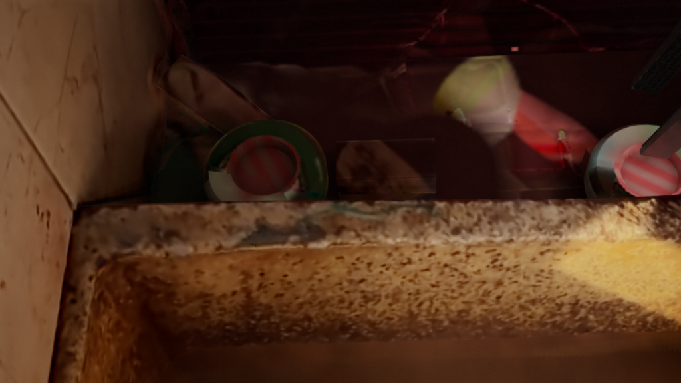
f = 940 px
How do the rusty sink basin at column 309, row 254 and the pinkish-brown strip at column 185, row 80 compare, which is closer to the camera?
1: the pinkish-brown strip
2: the rusty sink basin
2
How far back from the lens is point column 107, row 366?
1: 30.6 centimetres
2: 55.8 centimetres
2
camera-to-point column 296, row 22 minus camera-to-point column 260, row 360?
1: 17.4 centimetres
2: 33.8 centimetres
3: 9.0 centimetres
1
Point column 259, row 50 vs point column 587, row 241, which is nearer the lens?
1: point column 587, row 241
2: point column 259, row 50
1
How far does the camera sit from point column 404, row 250?
1: 79.2 centimetres
2: 113.1 centimetres
3: 38.9 centimetres
4: 55.5 centimetres
4
Please report the distance between the lens and point column 602, row 299.
1: 91.4 centimetres
2: 59.2 centimetres
2
